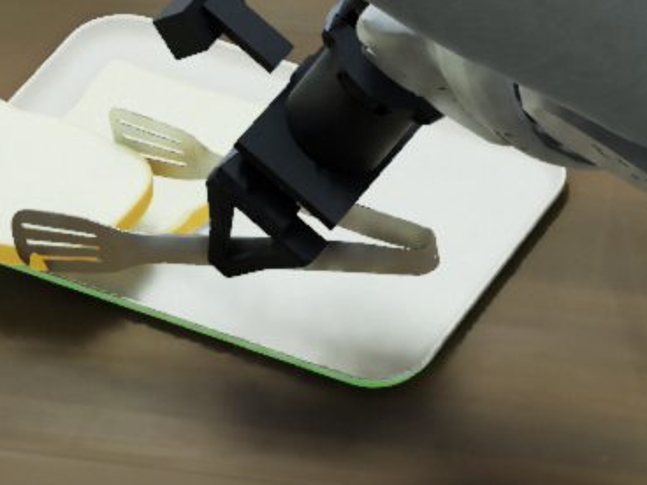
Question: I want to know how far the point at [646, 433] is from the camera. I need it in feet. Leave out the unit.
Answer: 8

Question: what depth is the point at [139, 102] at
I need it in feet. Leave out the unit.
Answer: 9

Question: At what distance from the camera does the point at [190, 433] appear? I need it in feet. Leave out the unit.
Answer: 8

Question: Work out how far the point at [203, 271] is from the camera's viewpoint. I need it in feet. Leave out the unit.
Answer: 9

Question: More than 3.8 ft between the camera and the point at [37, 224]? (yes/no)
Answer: yes

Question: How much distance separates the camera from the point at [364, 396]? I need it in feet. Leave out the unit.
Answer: 8

